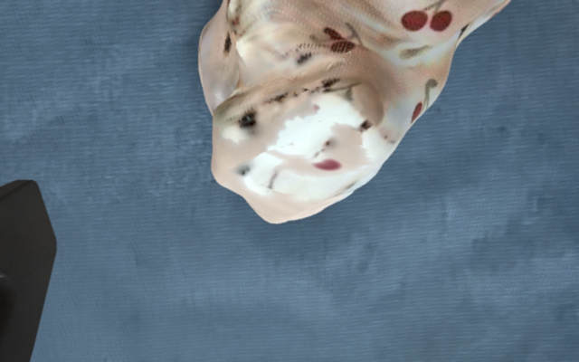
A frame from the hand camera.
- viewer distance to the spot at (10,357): 3.1 inches
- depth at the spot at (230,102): 4.5 inches
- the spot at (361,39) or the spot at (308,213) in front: the spot at (361,39)
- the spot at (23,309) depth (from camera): 3.2 inches
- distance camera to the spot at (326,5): 4.0 inches
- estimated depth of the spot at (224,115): 4.6 inches
